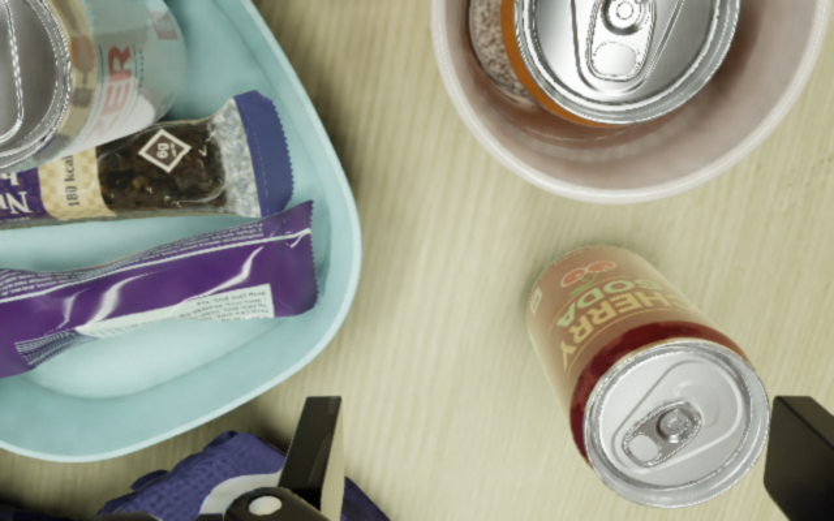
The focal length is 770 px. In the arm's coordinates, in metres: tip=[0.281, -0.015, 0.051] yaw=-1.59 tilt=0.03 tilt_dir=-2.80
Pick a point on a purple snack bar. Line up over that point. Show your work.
Purple snack bar: pixel (162, 287)
Going straight down, the gripper lands at: (478, 240)
Error right in the image ≈ -0.119 m
Error up in the image ≈ -0.007 m
Image right, in the arm's axes = (cos(yaw), sin(yaw)) = (cos(-1.59), sin(-1.59)) = (-0.019, -1.000)
Image up, in the arm's axes = (-sin(yaw), cos(yaw)) = (1.000, -0.019)
Move = error right × image right + error up × image up = -0.119 × (-0.019, -1.000) + (-0.007) × (1.000, -0.019) = (-0.005, 0.119) m
Goal = tip + move = (0.281, -0.015) + (-0.005, 0.119) = (0.276, 0.104) m
Distance to move = √((-0.005)² + 0.119²) = 0.119 m
Already lined up (within 0.02 m)? 0.119 ≥ 0.02, so no
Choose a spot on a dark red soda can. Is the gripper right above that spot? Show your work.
Dark red soda can: pixel (660, 358)
Going straight down, the gripper lands at: (478, 240)
Error right in the image ≈ 0.042 m
Error up in the image ≈ -0.008 m
Image right, in the arm's axes = (cos(yaw), sin(yaw)) = (cos(-1.59), sin(-1.59)) = (-0.019, -1.000)
Image up, in the arm's axes = (-sin(yaw), cos(yaw)) = (1.000, -0.019)
Move = error right × image right + error up × image up = 0.042 × (-0.019, -1.000) + (-0.008) × (1.000, -0.019) = (-0.009, -0.042) m
Goal = tip + move = (0.281, -0.015) + (-0.009, -0.042) = (0.272, -0.057) m
Distance to move = √((-0.009)² + (-0.042)²) = 0.043 m
Lined up (within 0.02 m)? 0.043 ≥ 0.02, so no
